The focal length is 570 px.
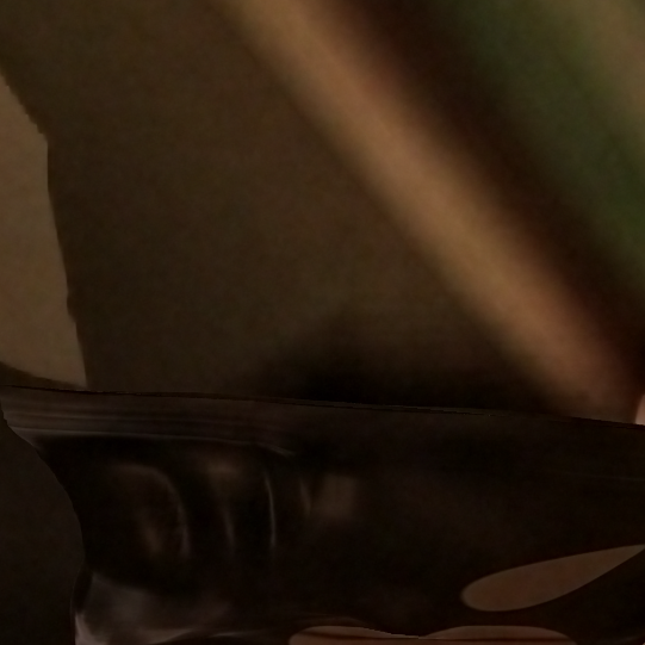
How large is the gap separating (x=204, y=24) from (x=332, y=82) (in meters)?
0.019

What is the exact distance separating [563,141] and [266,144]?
0.140ft

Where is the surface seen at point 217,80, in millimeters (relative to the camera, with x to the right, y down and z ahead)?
(-15, -34, 75)

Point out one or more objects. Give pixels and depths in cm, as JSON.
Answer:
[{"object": "snack bar", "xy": [523, 549], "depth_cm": 5.7}]

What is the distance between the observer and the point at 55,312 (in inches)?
3.79

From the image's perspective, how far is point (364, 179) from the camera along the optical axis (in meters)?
0.081

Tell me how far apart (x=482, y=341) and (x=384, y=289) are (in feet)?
0.062

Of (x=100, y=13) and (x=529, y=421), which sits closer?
(x=529, y=421)

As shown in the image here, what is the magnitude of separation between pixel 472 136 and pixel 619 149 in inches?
0.84

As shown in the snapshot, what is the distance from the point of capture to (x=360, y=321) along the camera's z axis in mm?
94

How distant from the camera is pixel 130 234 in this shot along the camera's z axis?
88 millimetres

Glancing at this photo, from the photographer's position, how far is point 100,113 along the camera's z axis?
7.9 centimetres

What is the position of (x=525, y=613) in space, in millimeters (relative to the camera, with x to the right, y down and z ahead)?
(20, 27, 60)

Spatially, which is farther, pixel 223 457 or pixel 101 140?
pixel 101 140

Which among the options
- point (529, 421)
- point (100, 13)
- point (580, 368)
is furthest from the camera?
point (580, 368)

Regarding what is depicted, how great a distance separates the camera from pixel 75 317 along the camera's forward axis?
0.097m

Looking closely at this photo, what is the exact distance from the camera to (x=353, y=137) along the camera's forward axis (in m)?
0.078

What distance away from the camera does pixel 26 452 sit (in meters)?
0.112
